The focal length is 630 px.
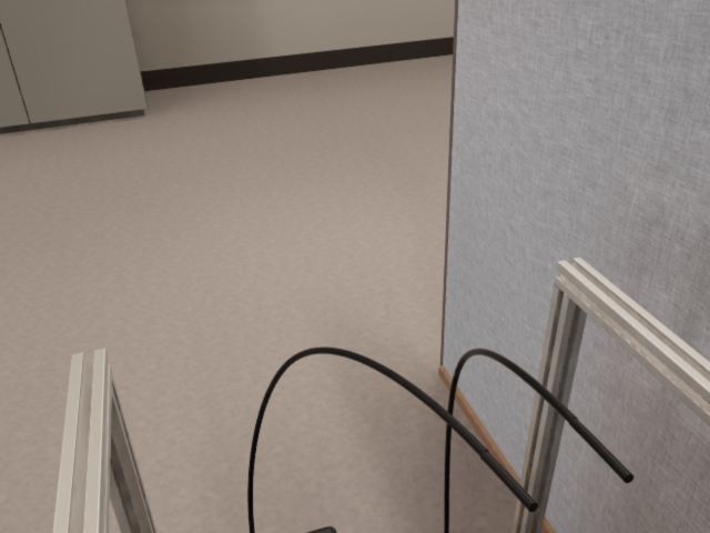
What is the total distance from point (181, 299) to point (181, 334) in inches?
6.08

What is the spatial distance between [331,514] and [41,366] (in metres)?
0.758

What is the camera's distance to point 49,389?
4.324ft

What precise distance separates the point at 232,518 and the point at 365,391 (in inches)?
14.44

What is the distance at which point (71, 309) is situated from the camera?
1.575 m

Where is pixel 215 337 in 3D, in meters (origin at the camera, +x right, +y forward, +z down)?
(-0.319, 1.453, 0.161)

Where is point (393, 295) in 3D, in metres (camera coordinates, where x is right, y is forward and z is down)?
(0.095, 1.574, 0.073)

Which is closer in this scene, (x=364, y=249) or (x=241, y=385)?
(x=241, y=385)

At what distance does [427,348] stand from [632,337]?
98.5 cm

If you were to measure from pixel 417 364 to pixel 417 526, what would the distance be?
1.307 ft

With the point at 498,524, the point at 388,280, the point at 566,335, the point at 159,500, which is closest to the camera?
the point at 566,335

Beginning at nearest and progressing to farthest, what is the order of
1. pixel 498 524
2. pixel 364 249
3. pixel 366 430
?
1. pixel 498 524
2. pixel 366 430
3. pixel 364 249

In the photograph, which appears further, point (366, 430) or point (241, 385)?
point (241, 385)

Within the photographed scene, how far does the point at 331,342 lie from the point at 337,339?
0.019 metres

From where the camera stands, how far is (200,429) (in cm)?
120.3

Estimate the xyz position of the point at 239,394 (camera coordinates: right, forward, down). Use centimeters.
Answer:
(-23.4, 128.2, 25.9)

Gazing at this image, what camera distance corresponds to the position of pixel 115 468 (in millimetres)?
424

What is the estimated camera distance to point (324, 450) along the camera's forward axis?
1.146 meters

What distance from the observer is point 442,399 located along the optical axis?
4.099 ft

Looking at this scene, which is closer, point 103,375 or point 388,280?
point 103,375

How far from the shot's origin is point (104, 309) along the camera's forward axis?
1569 mm

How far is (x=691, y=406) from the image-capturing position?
365 mm

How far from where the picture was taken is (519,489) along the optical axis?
0.757 ft
